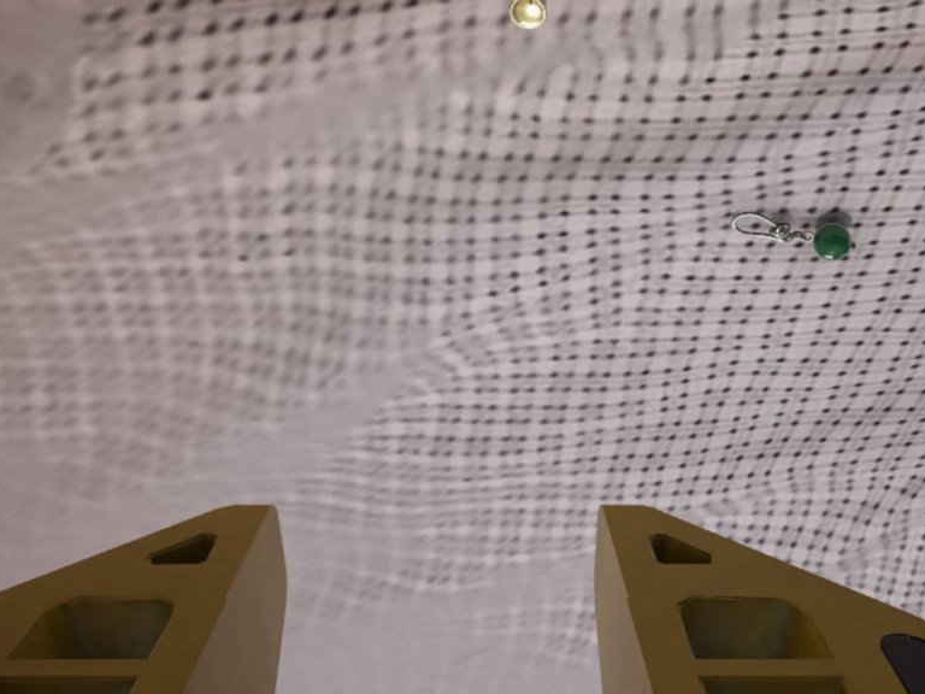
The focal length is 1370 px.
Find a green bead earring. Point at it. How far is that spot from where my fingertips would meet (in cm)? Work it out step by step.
Where the fingertips would meet: at (438, 541), depth ~ 14.3 cm
Green bead earring: at (828, 248), depth ~ 35.8 cm
Ahead = object depth - fingertip depth = 35.8 - 14.3 = 21.5 cm
Right of the fingertips ~ 9.2 cm
Down from the fingertips ~ -4.6 cm
Total distance = sqrt(ahead**2 + right**2 + down**2) = sqrt(21.5**2 + 9.2**2 + (-4.6)**2) = 23.8 cm
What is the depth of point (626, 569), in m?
0.123
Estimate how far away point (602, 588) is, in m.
0.138
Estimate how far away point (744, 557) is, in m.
0.126
